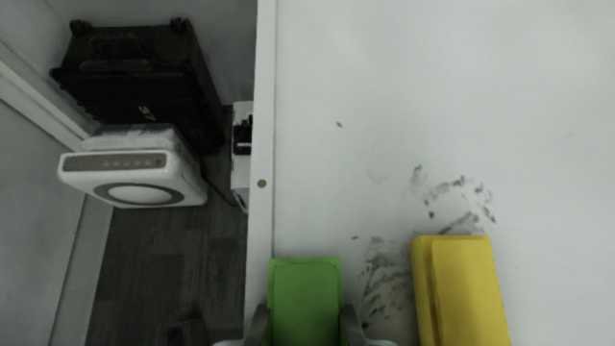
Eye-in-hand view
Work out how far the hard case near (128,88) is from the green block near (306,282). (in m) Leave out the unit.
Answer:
1.37
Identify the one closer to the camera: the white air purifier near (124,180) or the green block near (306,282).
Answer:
green block
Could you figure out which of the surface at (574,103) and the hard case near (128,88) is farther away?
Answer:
hard case near (128,88)
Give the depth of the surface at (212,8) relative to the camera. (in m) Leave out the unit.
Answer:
1.26
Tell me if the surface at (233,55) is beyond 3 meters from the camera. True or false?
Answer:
False.
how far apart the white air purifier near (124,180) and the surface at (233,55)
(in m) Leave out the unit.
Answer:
0.68
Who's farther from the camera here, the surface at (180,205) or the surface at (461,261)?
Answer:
surface at (180,205)
